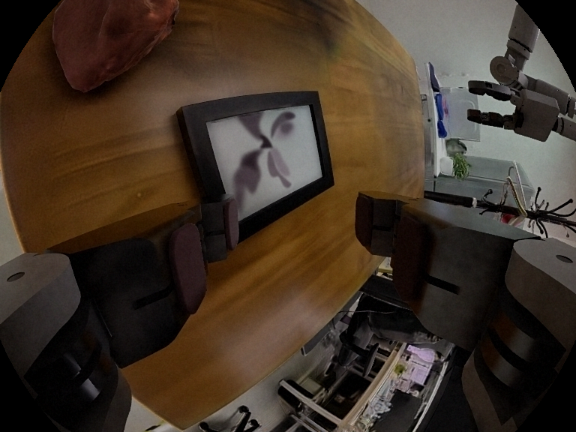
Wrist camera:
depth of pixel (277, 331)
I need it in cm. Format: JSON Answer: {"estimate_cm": 25.4}
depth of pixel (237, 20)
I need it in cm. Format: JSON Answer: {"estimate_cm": 14.3}
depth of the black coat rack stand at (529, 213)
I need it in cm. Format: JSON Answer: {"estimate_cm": 58.3}
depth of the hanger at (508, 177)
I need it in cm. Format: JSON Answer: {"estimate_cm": 58.9}
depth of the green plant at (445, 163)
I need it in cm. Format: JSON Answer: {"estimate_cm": 98.4}
